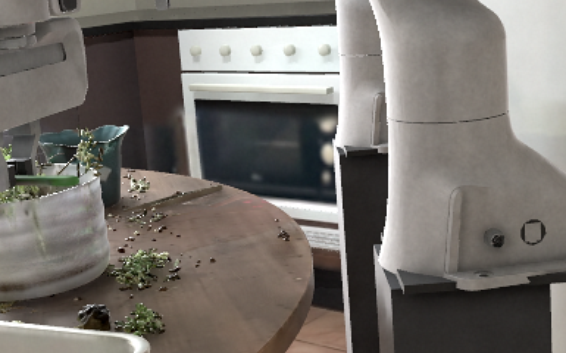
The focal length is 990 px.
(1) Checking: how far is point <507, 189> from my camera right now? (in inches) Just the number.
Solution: 34.4
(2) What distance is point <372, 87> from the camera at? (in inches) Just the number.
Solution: 57.8
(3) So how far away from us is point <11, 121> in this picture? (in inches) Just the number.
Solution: 27.9
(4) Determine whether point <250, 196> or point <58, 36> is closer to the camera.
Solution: point <58, 36>
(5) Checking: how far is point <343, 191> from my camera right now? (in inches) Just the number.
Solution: 58.7
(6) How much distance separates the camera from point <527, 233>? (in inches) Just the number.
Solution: 34.9
